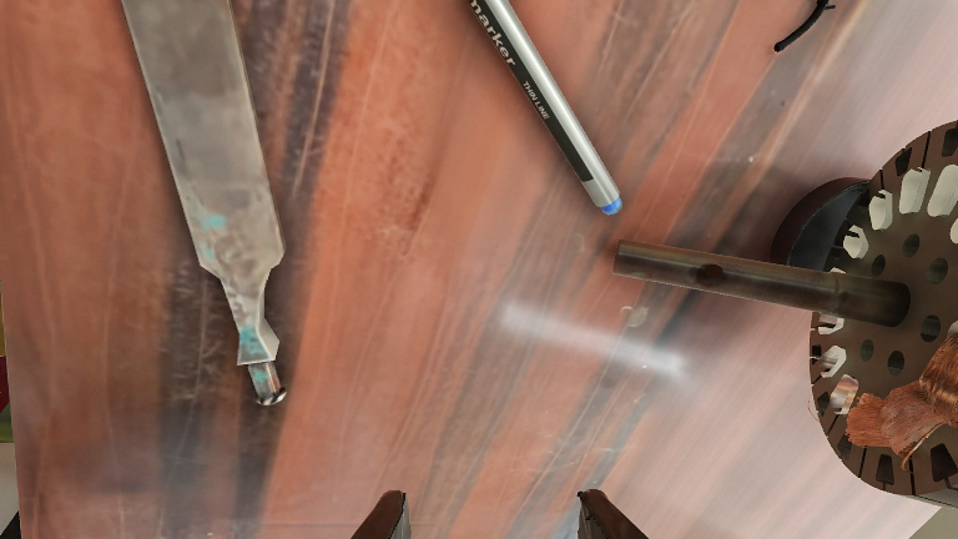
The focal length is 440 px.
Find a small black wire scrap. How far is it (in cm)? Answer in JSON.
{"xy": [820, 4], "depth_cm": 16.3}
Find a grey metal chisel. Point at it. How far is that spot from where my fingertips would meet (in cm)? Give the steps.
Where the fingertips would meet: at (494, 508), depth ≈ 10.6 cm
Grey metal chisel: at (232, 210), depth ≈ 14.4 cm
Ahead = object depth − fingertip depth = 14.4 − 10.6 = 3.8 cm
Right of the fingertips ≈ -8.4 cm
Down from the fingertips ≈ -7.6 cm
Distance = √(ahead² + right² + down²) = √(3.8² + (-8.4)² + (-7.6)²) = 11.9 cm
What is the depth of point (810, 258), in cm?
22.0
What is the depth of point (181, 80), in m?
0.127
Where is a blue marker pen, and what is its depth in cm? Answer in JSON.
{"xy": [532, 75], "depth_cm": 14.2}
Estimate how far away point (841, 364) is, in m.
0.186
